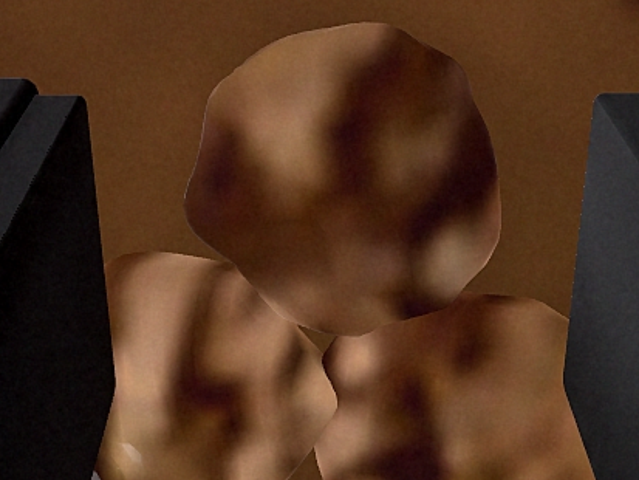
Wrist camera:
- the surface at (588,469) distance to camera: 108 millimetres
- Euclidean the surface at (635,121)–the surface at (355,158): 38 millimetres
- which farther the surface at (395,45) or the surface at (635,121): The surface at (395,45)
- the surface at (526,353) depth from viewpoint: 107 millimetres
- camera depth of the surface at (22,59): 103 millimetres
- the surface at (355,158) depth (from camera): 100 millimetres
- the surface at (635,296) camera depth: 62 millimetres
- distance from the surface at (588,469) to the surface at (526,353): 13 millimetres
